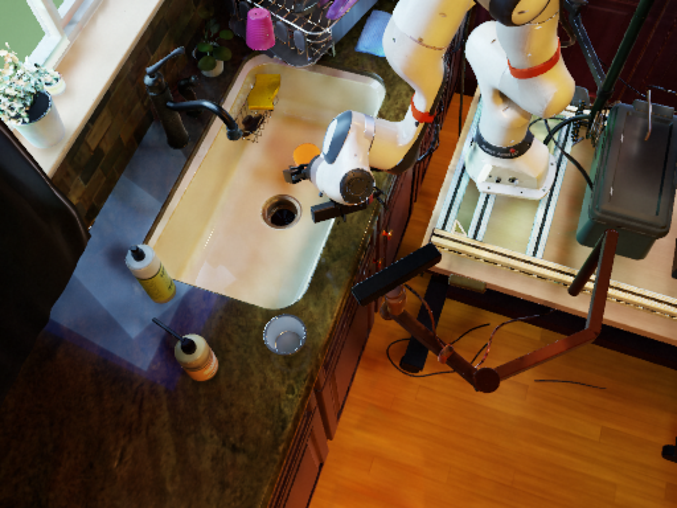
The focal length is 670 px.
1. distance camera the dish soap bottle located at (152,278)
Use m.
About 1.39 m from the camera.
2. Does the sink drain located at (274,208) have a width larger than 0.05 m?
Yes.
3. The bowl located at (283,330) is how far from the faucet located at (163,97) in m?
Around 0.60 m.
4. Tell me the distance between the camera and the potted plant located at (19,111). Use m.
Estimated at 1.25 m.
5. How far from the camera would you say the faucet located at (163,97) is in m?
Looks like 1.53 m.
6. What's the grasp width for the yellow sponge located at (257,102) in m?
I'd estimate 0.08 m.
